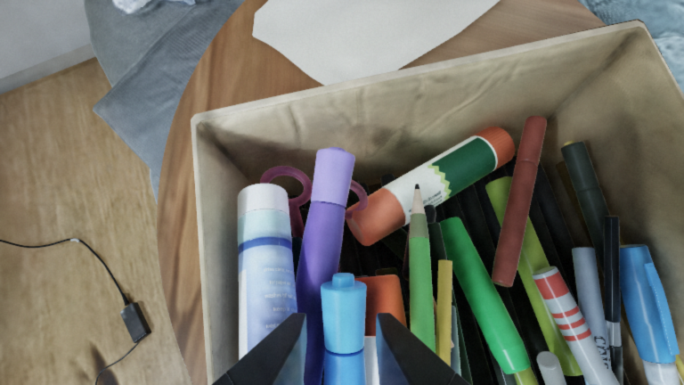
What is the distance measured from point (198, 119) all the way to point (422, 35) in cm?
20.9

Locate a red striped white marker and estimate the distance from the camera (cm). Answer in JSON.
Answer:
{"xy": [592, 364], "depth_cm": 15.9}

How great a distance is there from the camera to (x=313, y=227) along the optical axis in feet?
0.489

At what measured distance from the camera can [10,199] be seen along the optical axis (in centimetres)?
131.3

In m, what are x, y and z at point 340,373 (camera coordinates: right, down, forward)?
(-0.001, 0.068, 0.132)

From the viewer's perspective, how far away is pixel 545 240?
0.199 m

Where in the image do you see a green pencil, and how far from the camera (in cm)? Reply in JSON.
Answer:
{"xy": [419, 323], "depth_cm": 14.5}

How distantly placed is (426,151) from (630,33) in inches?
4.23

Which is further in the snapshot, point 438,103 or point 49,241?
point 49,241

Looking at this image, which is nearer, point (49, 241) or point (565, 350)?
point (565, 350)

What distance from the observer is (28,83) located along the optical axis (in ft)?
4.775

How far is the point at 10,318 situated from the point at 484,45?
1615 mm

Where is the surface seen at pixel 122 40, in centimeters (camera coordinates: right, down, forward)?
(-57.3, -39.7, 92.5)

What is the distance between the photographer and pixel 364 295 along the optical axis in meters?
0.136

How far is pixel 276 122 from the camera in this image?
161 millimetres

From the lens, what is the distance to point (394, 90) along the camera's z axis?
0.515 feet

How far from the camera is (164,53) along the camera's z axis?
82.5cm

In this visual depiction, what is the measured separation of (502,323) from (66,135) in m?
1.683

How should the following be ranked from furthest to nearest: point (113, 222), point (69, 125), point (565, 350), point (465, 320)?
point (69, 125) > point (113, 222) > point (465, 320) > point (565, 350)
